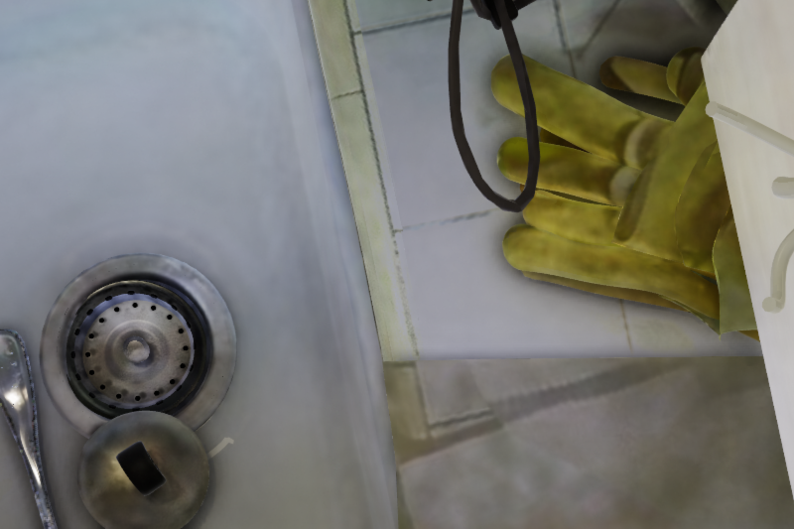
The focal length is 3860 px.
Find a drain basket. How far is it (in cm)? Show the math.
Position in the image: (147, 352)
Edges: (66, 349), (206, 349)
Size in pixels = 206 - 66 = 140 px
True size ≈ 8.2 cm
Distance from the camera = focal length × true size / size in pixels = 3860 × 8.2 / 140 = 226.1 cm
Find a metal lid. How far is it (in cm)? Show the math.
Position in the image: (140, 489)
Edges: (77, 469), (209, 469)
Size in pixels = 209 - 77 = 132 px
True size ≈ 7.6 cm
Distance from the camera = focal length × true size / size in pixels = 3860 × 7.6 / 132 = 222.2 cm
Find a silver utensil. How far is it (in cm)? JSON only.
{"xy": [7, 346], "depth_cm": 225.7}
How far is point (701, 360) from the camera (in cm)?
205.9
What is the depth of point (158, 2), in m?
2.265
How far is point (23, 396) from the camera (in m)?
2.251
